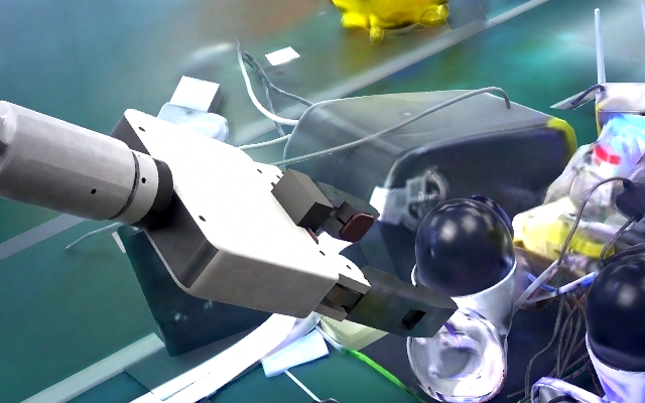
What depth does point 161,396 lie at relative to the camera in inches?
42.96

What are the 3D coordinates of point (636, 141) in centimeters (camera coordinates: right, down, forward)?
(33.7, -6.4, 109.0)

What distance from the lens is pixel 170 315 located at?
3.699ft

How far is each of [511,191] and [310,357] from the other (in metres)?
0.284

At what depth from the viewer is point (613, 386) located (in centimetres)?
87.0

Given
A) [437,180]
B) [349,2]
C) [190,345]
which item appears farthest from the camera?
[349,2]

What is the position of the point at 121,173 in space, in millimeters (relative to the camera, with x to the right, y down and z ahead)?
(-121, -17, 612)

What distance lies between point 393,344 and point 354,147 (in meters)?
0.216

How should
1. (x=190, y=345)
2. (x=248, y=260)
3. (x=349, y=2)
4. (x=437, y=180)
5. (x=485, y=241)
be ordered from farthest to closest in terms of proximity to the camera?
1. (x=349, y=2)
2. (x=190, y=345)
3. (x=437, y=180)
4. (x=485, y=241)
5. (x=248, y=260)

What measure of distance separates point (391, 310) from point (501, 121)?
1.401ft

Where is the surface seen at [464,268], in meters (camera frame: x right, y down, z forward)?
(0.136, 0.064, 0.974)

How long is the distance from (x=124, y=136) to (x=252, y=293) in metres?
0.142

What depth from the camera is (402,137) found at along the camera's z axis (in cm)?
107.4

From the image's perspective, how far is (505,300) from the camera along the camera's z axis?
995 millimetres

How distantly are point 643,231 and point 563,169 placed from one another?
20.2cm

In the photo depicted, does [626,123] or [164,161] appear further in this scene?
[626,123]

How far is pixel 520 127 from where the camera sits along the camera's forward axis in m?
1.113

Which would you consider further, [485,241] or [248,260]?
[485,241]

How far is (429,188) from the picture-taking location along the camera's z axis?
1.057 meters

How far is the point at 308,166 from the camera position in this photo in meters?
1.173

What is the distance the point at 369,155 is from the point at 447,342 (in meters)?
0.225

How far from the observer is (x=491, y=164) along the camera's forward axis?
1.094 meters

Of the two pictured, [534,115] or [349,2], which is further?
[349,2]
